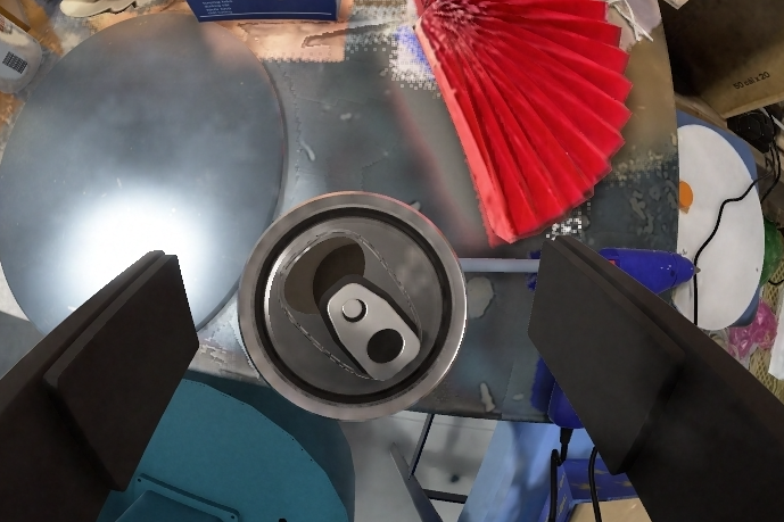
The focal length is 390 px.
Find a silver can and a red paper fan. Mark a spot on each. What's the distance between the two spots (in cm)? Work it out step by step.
Silver can: at (338, 311), depth ≈ 8.6 cm
Red paper fan: at (523, 149), depth ≈ 20.2 cm
Offset in the image plane ≈ 12.9 cm
Depth offset = 20.2 - 8.6 = 11.6 cm
Straight-line distance = √(offset in the image plane² + depth offset²) = √(12.9² + 11.6²) = 17.3 cm
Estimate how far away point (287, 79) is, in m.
0.215
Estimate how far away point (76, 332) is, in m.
0.045
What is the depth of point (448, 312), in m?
0.089
